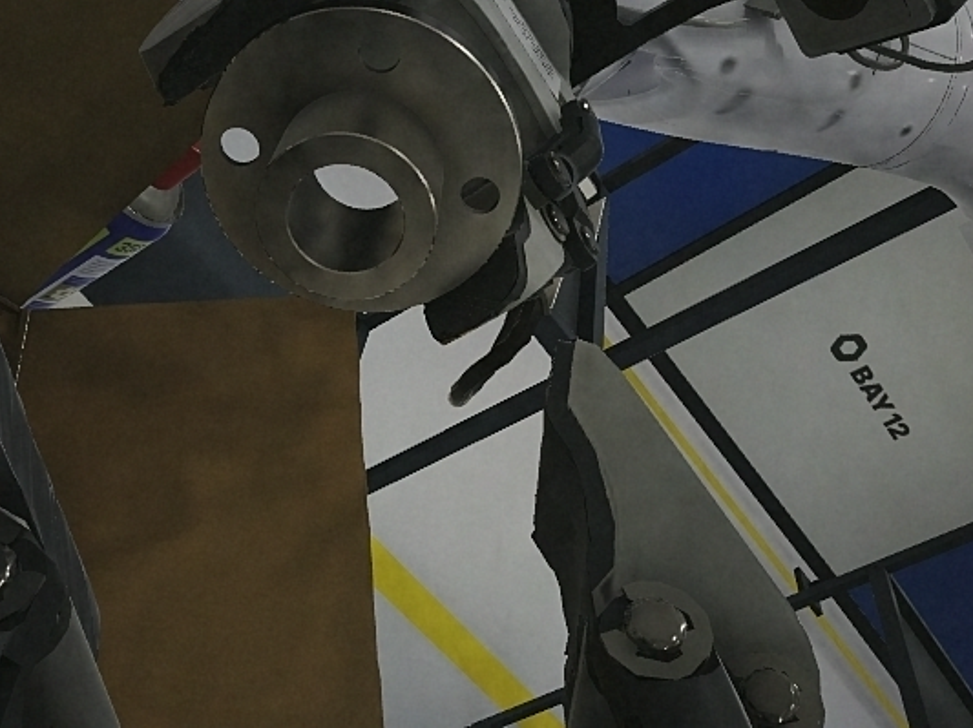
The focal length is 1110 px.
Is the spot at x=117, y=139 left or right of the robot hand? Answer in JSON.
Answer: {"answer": "left"}
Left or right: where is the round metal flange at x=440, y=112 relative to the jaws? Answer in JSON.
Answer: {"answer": "right"}
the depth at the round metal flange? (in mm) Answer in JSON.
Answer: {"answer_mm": 182}
